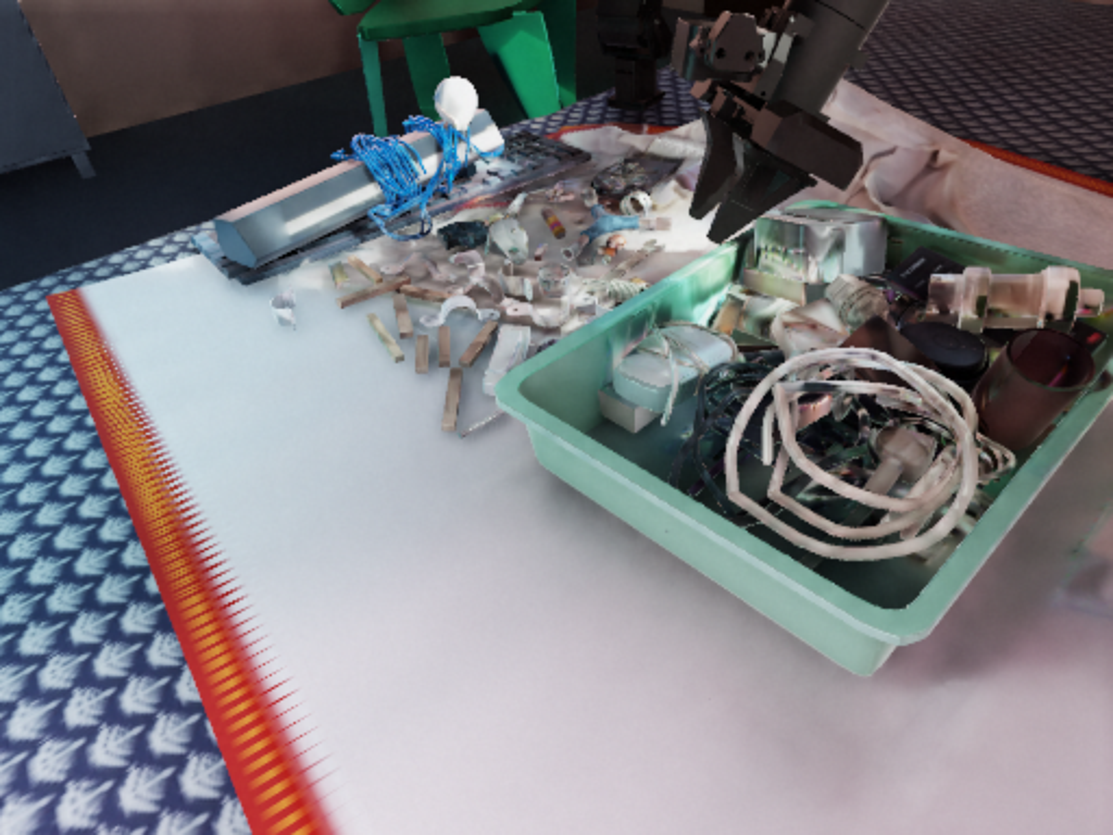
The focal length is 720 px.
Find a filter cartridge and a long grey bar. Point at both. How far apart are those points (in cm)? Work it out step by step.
Filter cartridge: at (948, 305), depth ≈ 50.2 cm
Long grey bar: at (266, 227), depth ≈ 67.9 cm
Offset in the image plane ≈ 55.4 cm
Depth offset = 67.9 − 50.2 = 17.7 cm
Straight-line distance = √(offset in the image plane² + depth offset²) = √(55.4² + 17.7²) = 58.2 cm
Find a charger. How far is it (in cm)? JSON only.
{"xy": [692, 346], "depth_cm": 51.5}
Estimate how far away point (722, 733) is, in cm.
34.5
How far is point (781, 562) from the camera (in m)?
0.34
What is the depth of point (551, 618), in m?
0.40
